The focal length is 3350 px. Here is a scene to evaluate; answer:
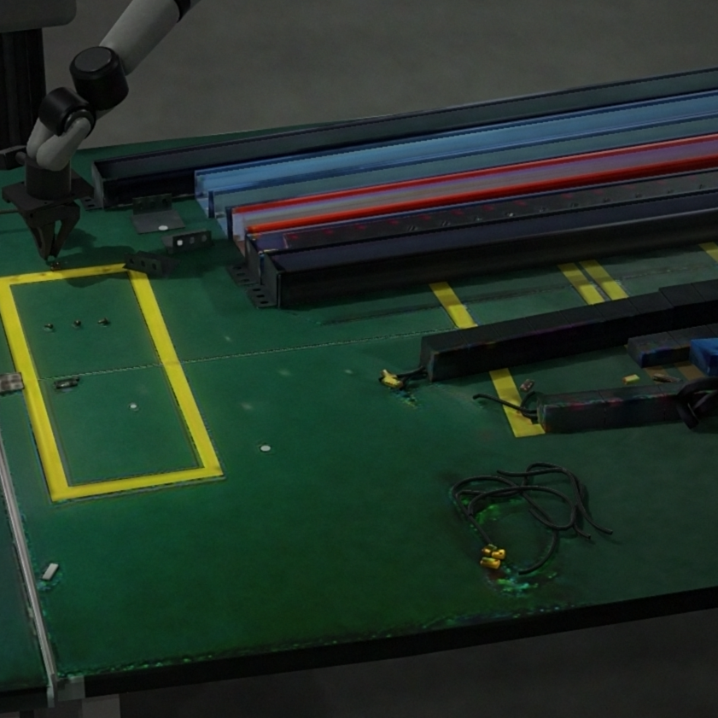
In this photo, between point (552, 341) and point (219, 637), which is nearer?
point (219, 637)

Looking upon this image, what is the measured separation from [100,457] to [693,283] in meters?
0.780

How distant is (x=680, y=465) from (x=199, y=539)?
56.0 cm

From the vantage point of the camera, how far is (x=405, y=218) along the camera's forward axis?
427.2 centimetres

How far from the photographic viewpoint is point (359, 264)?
4.153m

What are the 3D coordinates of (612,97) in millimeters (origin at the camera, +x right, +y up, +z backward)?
(350, 360, -4614)

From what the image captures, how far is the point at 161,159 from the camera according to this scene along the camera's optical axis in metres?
4.440

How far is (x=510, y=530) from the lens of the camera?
369.4 centimetres

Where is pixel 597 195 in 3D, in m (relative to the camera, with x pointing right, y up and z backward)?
(0.308, 0.211, -4.321)

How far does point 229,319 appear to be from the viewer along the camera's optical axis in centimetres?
412.9

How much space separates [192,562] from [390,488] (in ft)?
0.860

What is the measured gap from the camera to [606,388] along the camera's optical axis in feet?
12.804

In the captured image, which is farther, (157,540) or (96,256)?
(96,256)

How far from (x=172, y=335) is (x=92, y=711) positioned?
664mm

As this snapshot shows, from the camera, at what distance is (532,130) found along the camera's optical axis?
451.8 centimetres

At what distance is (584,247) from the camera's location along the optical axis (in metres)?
4.232
